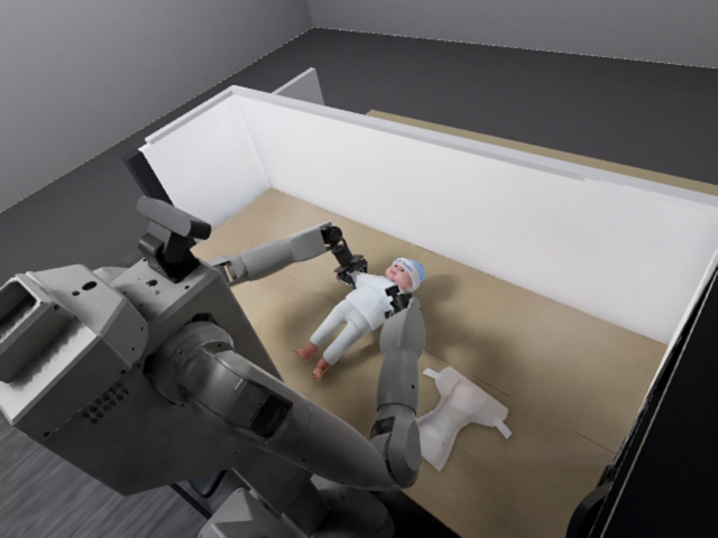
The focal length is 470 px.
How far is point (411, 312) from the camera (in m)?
1.255
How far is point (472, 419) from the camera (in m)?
1.353
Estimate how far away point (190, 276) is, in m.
0.861
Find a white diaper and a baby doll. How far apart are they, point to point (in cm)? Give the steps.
White diaper: pixel (454, 407), depth ≈ 139.0 cm
Baby doll: pixel (359, 318), depth ≈ 150.4 cm
Offset across the image ≈ 38.1 cm
Depth offset = 150.4 - 139.0 = 11.4 cm
Total distance = √(offset across the image² + depth offset²) = √(38.1² + 11.4²) = 39.8 cm
